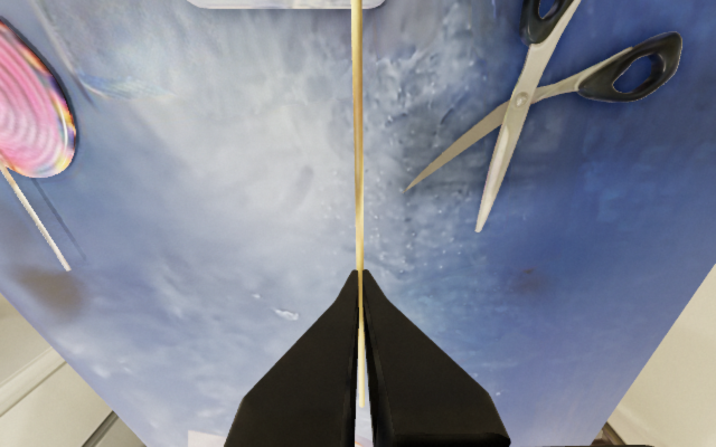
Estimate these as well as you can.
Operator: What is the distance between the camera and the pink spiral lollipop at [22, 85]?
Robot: Around 182 millimetres
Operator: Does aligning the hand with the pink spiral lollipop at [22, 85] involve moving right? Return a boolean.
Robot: False
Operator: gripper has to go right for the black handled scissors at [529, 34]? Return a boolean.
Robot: True
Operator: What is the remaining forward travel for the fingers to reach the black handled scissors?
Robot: Around 123 millimetres
